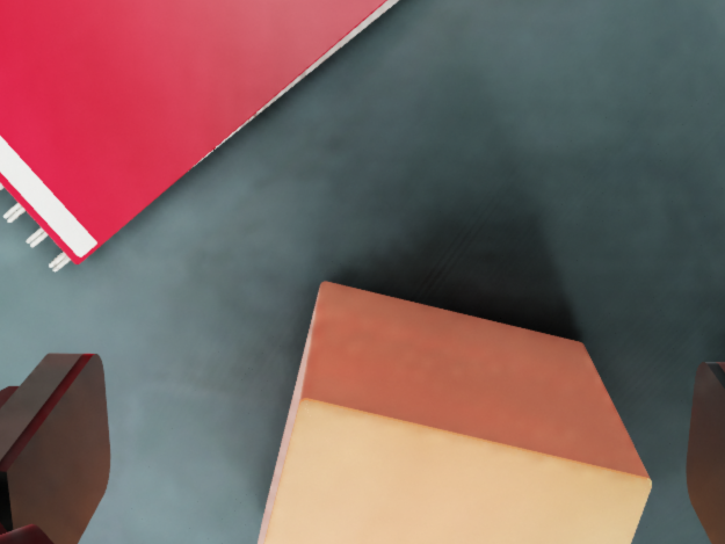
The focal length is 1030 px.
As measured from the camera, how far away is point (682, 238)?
0.817 feet

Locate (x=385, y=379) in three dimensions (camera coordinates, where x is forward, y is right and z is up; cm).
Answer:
(20.5, 0.5, -2.2)

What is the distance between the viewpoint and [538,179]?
0.245m

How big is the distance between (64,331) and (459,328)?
100 mm

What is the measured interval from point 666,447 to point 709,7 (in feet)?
0.364

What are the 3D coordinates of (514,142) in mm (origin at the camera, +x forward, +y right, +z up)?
(243, 36, 31)

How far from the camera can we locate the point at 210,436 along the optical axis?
26.9cm

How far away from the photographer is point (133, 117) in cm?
23.3

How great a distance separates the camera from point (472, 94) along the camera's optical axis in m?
0.239

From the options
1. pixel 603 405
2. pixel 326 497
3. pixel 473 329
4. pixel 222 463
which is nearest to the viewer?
pixel 326 497

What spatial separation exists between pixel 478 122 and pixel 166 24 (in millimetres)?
75

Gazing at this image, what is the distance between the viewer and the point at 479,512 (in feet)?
0.637

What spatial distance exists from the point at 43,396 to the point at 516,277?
0.477ft

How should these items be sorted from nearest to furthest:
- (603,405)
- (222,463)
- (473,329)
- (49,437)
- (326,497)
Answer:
(49,437) < (326,497) < (603,405) < (473,329) < (222,463)

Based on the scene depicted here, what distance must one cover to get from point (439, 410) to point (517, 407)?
0.065 feet

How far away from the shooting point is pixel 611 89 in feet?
0.782

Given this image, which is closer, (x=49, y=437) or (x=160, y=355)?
(x=49, y=437)

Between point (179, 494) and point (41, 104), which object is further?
point (179, 494)

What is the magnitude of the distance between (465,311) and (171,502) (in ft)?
0.310

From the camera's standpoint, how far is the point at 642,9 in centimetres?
23.2

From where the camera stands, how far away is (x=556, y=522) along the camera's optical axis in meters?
0.195

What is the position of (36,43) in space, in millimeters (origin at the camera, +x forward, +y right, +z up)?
(229, -73, 51)

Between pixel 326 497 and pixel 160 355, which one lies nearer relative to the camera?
pixel 326 497
